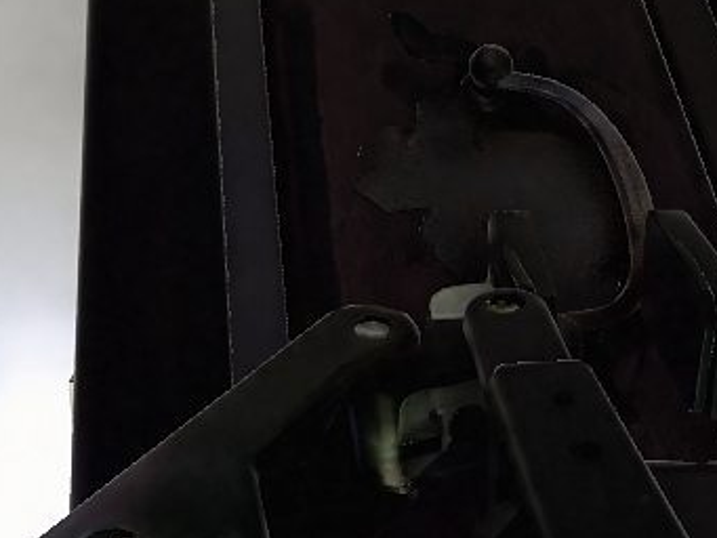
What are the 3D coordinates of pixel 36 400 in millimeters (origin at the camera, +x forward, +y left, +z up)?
(863, 292, -117)

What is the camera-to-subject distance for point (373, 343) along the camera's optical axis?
118mm

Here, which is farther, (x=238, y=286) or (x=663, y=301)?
(x=238, y=286)

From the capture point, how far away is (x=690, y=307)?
139 mm

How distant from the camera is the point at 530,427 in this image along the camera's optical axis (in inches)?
3.66

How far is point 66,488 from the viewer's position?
1168 mm

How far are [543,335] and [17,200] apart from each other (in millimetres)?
484

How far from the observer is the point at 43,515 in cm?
128.3

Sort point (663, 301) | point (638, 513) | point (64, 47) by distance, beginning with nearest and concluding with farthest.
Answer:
point (638, 513) < point (663, 301) < point (64, 47)

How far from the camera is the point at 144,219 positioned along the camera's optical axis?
0.163 meters

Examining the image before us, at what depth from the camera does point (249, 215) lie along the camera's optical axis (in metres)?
0.183

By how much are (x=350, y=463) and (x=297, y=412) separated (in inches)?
1.21

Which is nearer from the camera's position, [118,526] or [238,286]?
[118,526]

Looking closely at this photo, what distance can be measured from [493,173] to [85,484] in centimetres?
9.9

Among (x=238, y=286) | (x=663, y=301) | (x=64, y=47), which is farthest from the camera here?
(x=64, y=47)

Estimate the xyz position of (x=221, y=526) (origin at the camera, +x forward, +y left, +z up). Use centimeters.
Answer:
(8.8, 1.3, -2.4)

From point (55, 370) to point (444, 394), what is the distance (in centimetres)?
73.5

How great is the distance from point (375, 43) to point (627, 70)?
61 millimetres

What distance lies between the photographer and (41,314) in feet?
2.274

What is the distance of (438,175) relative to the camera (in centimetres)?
18.9

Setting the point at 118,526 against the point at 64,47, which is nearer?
the point at 118,526

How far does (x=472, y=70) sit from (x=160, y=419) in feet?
0.314

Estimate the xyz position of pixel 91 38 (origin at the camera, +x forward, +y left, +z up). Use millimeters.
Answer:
(180, 53, 46)
